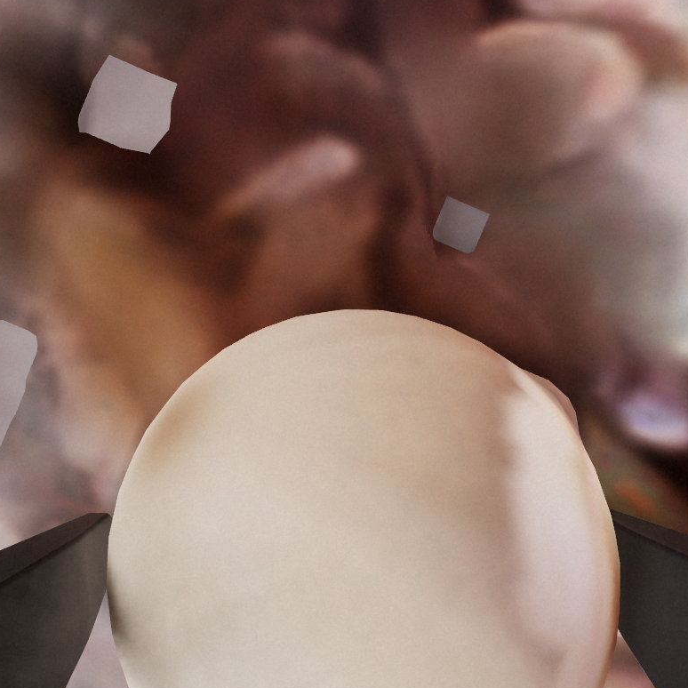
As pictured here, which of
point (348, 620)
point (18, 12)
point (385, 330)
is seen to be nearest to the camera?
point (348, 620)

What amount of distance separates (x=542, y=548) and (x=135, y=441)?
98 mm

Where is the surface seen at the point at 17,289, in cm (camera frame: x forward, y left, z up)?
(13.4, 7.8, 1.3)

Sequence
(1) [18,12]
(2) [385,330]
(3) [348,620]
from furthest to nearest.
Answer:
(1) [18,12], (2) [385,330], (3) [348,620]

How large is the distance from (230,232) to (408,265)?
0.137ft

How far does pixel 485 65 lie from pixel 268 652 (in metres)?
0.124

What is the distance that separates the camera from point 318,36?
0.438 feet

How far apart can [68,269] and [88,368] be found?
2.3 centimetres

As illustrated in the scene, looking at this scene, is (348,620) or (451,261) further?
(451,261)

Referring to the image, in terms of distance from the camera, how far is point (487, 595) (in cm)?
6.4

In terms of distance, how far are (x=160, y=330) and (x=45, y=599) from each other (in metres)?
0.068

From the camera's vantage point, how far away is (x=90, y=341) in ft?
0.432

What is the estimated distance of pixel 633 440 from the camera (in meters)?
0.123

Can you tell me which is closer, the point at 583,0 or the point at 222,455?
the point at 222,455

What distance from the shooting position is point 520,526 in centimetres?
6.8

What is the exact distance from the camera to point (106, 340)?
0.132 m

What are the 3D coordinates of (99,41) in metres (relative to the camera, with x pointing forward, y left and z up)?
(0.134, 0.058, 0.072)

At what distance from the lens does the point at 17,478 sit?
0.134 meters

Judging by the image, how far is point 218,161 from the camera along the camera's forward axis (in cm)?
13.5

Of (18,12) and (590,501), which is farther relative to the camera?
(18,12)

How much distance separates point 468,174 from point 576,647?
0.103 m

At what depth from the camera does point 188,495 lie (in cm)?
7.1

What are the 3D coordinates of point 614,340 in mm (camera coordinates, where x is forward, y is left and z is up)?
(129, -59, 1)
